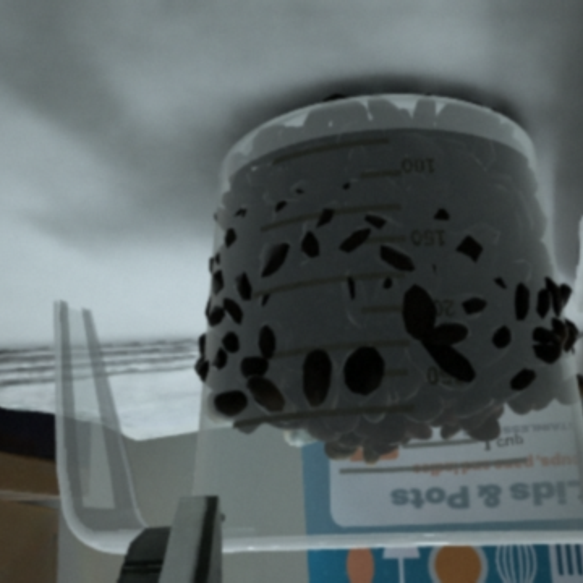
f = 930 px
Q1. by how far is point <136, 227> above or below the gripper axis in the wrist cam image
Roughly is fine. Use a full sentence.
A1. The up/down offset of point <136, 227> from the tool axis, in the gripper's frame, is 4 centimeters up.

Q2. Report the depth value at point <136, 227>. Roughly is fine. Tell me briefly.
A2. Looking through the camera, point <136, 227> is about 26 centimeters away.

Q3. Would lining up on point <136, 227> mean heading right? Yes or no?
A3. no

